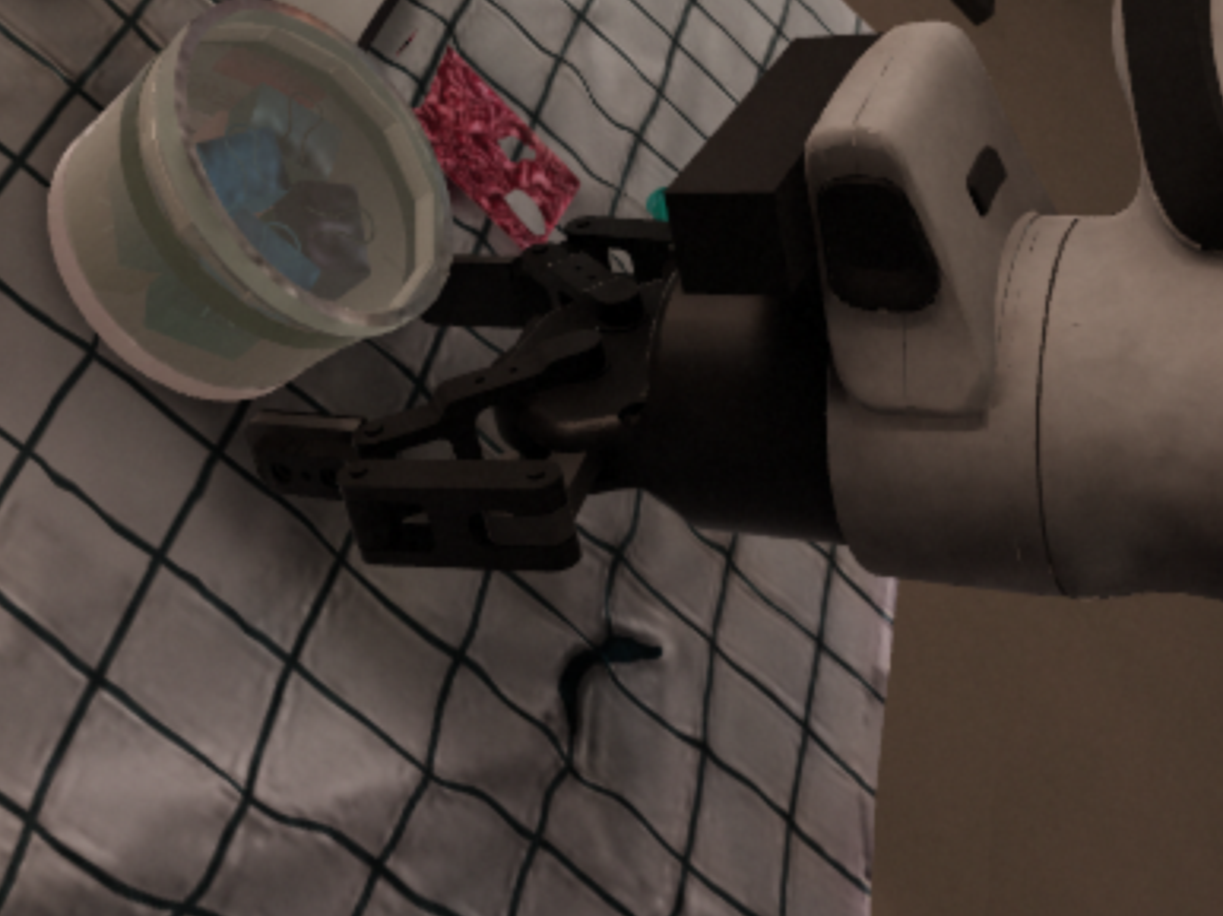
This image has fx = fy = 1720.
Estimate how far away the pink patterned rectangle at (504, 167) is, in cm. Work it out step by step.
Real size ≈ 6.8 cm
Edge pixels: (429, 92), (557, 220)
Size in the image = sqrt((557 - 429)^2 + (220 - 92)^2) = 181 px
Distance from the camera = focal length * real size / size in the image = 1720 * 6.8 / 181 = 64.6 cm
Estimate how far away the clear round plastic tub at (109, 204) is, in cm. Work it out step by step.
Real size ≈ 9.0 cm
Edge pixels: (89, 127), (264, 392)
Size in the image = sqrt((264 - 89)^2 + (392 - 127)^2) = 318 px
Distance from the camera = focal length * real size / size in the image = 1720 * 9.0 / 318 = 48.7 cm
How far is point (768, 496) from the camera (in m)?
0.408
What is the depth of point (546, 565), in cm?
41.1
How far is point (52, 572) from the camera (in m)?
0.435
